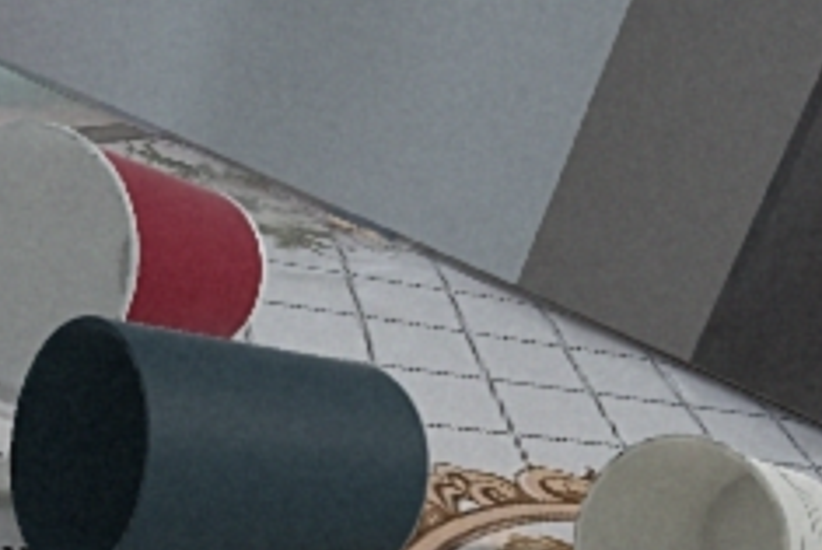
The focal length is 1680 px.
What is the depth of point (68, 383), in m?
0.475
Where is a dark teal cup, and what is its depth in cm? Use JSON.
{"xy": [103, 446], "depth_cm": 48.9}
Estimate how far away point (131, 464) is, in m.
0.495
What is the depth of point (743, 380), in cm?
131.3
